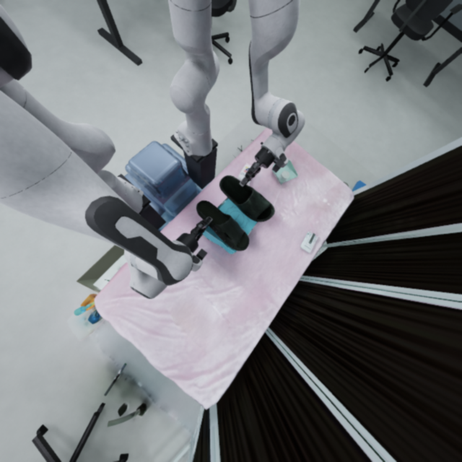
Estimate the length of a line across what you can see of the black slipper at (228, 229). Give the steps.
Actual span ≈ 28.1 cm
Edges: (200, 201), (246, 248)
Span in pixels = √((246 - 200)² + (248 - 201)²) = 66 px
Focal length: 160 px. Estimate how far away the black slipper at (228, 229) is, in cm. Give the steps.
Depth = focal length × actual span / span in pixels = 160 × 28.1 / 66 = 68.1 cm
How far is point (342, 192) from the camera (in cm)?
100.4
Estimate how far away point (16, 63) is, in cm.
20.2
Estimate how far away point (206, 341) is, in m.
0.734
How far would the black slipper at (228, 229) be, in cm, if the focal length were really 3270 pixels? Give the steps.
Depth = focal length × actual span / span in pixels = 3270 × 28.1 / 66 = 1392.2 cm
